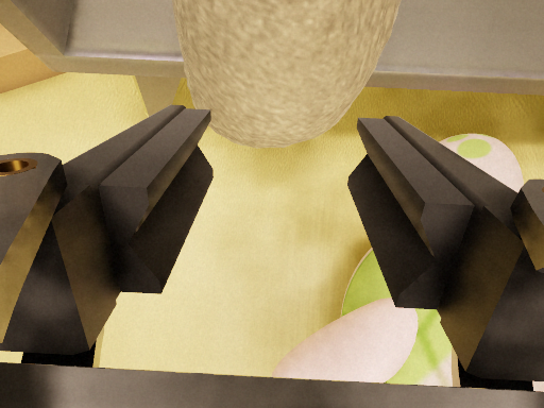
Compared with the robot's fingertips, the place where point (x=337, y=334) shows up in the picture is lower.
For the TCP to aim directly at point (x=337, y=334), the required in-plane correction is 3 centimeters right and 11 centimeters down.
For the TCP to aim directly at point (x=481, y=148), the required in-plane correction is 14 centimeters right and 4 centimeters down.
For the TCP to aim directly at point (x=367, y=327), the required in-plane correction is 5 centimeters right and 11 centimeters down.
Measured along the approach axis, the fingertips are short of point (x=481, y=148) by 13 centimeters.
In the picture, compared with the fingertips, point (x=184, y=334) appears lower.
